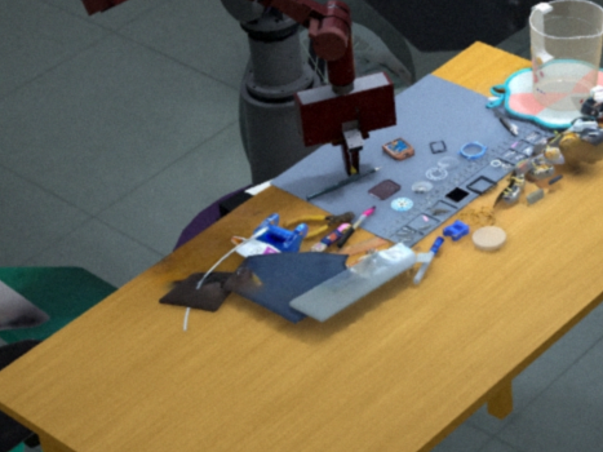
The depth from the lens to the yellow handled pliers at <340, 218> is 2.9 meters.
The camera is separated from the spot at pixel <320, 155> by 3.1 meters.
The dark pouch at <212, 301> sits 2.8 meters from the camera.
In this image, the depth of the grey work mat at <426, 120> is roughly 3.2 meters.
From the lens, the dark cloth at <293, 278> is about 2.8 meters away.
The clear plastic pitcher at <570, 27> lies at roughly 3.1 meters from the camera.
